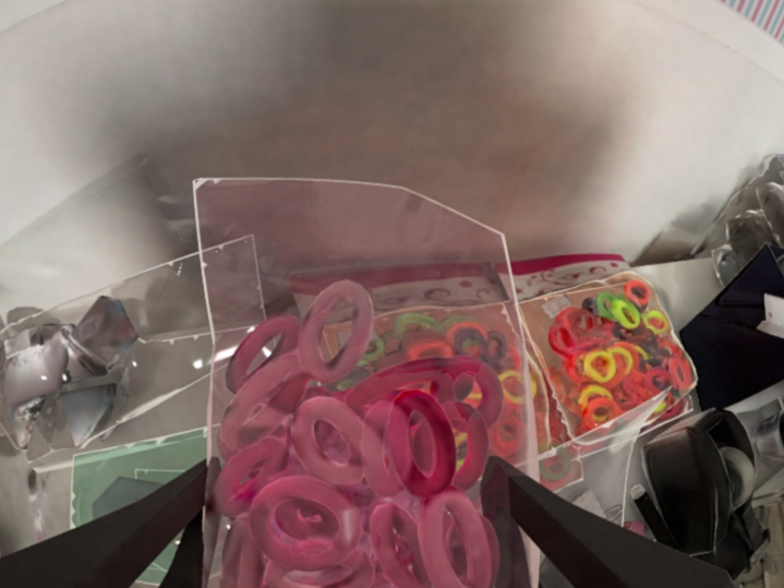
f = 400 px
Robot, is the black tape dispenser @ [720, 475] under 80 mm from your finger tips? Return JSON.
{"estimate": false}
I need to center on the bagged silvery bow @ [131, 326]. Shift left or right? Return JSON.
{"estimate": "left"}
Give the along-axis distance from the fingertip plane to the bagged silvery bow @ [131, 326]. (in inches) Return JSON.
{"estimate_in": 1.9}
